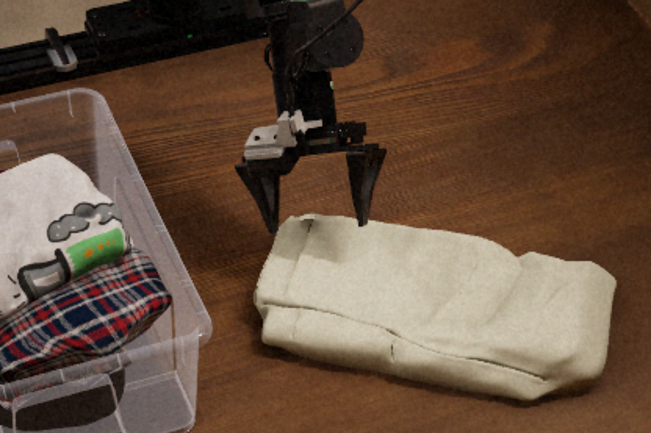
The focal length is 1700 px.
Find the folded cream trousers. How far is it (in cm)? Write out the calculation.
Pixel: (463, 325)
Opposite edges: (261, 271), (608, 341)
Span in pixels = √((608 - 261)² + (341 - 271)²) = 354 px
Physical span ≈ 34.8 cm
Distance from the camera = focal length × physical span / span in pixels = 1700 × 34.8 / 354 = 167.1 cm
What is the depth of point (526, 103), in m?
1.950
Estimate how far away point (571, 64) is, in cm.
200.7
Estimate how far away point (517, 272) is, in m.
1.698
